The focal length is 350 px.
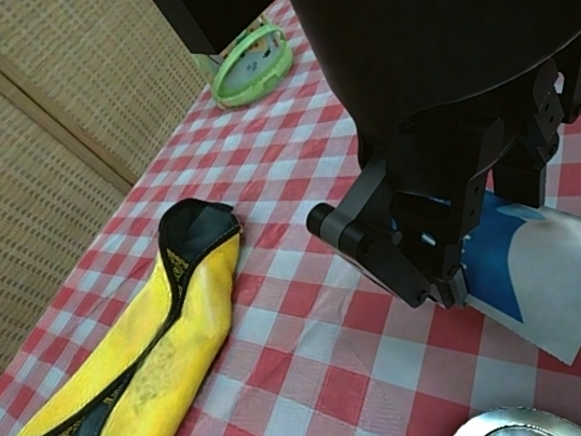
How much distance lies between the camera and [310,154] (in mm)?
405

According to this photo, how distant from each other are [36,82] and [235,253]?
68.5 centimetres

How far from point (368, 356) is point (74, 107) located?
85.2 cm

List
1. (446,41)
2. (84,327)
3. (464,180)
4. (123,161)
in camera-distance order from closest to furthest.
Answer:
(446,41) < (464,180) < (84,327) < (123,161)

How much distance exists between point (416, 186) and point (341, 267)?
18.5 centimetres

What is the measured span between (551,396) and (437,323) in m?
0.068

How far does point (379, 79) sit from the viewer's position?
0.088m

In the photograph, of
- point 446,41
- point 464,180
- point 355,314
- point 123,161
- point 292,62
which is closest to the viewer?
point 446,41

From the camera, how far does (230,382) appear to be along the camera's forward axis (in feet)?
0.880

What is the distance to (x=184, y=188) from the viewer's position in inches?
19.59

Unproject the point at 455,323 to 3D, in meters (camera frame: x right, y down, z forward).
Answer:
(0.105, 0.068, 0.219)

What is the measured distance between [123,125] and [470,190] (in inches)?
36.93

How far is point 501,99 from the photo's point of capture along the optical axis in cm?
12.0

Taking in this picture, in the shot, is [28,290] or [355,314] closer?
[355,314]

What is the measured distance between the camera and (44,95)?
758mm

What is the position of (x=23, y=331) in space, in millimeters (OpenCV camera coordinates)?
(-547, 235, 704)

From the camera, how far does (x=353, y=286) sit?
0.890ft

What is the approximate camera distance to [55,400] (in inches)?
12.02

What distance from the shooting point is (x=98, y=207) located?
33.08 inches

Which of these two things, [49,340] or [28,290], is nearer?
[49,340]

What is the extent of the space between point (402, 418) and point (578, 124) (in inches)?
9.77

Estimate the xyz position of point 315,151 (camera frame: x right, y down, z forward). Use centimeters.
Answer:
(2.8, -7.2, 40.5)

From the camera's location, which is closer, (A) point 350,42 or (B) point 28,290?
(A) point 350,42
